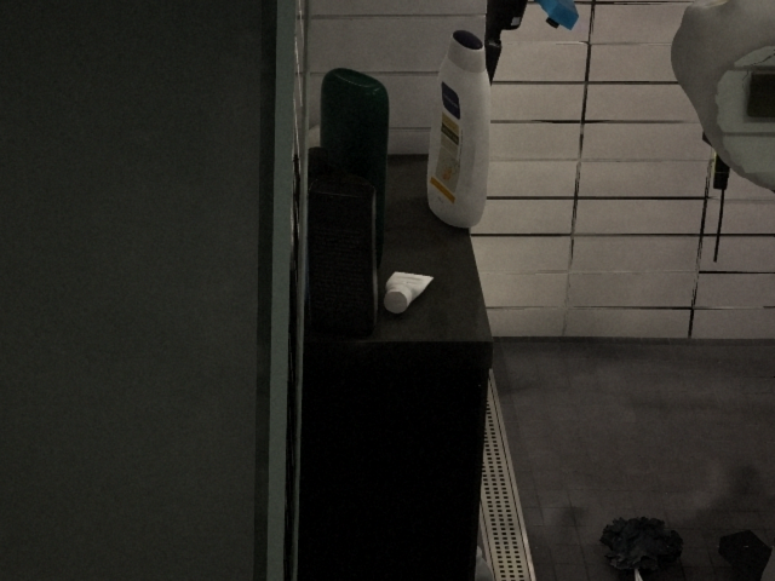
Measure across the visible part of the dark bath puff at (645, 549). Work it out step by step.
Real size ≈ 10.1 cm
Opposite edges: (620, 518), (659, 567)
Apparent size = sqrt((659 - 620)^2 + (567 - 518)^2) = 63 px
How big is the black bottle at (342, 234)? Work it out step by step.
Real size ≈ 14.8 cm
Opposite edges: (342, 181), (342, 316)
Apparent size = 316 - 181 = 135 px
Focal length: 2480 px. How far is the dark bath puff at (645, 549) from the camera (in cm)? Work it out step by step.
Depth = focal length * real size / apparent size = 2480 * 10.1 / 63 = 397.6 cm
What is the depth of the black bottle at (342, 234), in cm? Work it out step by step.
Depth = focal length * real size / apparent size = 2480 * 14.8 / 135 = 271.9 cm
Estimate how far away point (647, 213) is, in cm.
435.2
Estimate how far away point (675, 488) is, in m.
4.07
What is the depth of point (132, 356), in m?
3.18
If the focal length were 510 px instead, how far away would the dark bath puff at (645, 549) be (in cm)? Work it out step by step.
Depth = focal length * real size / apparent size = 510 * 10.1 / 63 = 81.8 cm
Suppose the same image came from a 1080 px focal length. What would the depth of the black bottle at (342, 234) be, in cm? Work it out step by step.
Depth = focal length * real size / apparent size = 1080 * 14.8 / 135 = 118.4 cm
